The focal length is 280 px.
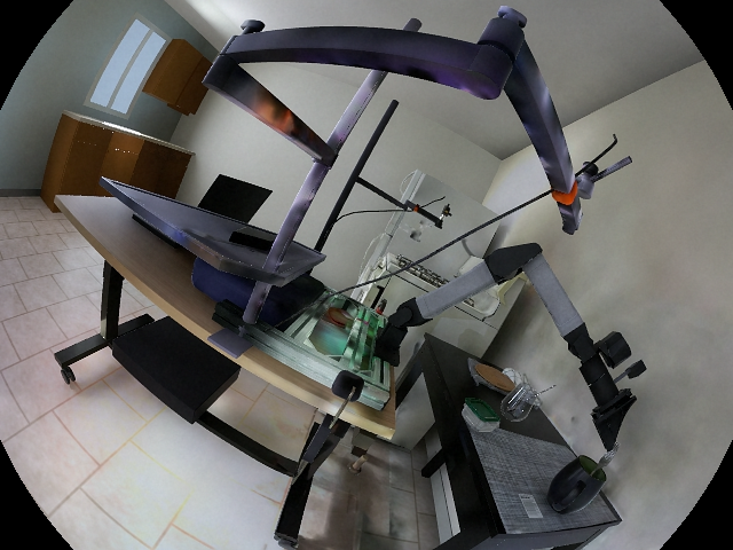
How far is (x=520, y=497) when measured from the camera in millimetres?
338

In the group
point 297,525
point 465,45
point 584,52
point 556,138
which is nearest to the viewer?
point 465,45

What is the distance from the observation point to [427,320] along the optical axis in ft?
2.291

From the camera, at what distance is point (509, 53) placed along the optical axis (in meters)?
0.093

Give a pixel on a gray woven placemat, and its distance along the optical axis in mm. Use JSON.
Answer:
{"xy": [527, 473], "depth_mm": 419}

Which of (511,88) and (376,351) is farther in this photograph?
(376,351)

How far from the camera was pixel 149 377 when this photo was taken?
772 millimetres

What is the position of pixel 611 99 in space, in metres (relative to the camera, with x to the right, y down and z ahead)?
(1.449, -1.042, 0.935)

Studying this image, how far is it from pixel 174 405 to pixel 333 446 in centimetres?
61.2

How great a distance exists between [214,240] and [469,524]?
71.9 centimetres

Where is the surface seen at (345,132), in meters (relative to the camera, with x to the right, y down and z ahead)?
(-0.037, -0.247, 0.436)

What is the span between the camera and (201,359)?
1032 mm

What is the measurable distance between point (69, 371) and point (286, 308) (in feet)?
3.469

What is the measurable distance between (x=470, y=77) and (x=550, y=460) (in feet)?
2.699

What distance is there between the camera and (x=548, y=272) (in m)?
0.507

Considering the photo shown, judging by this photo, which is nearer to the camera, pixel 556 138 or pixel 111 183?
pixel 556 138

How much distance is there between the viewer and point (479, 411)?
0.551m

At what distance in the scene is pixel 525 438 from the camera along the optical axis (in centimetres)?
57.3
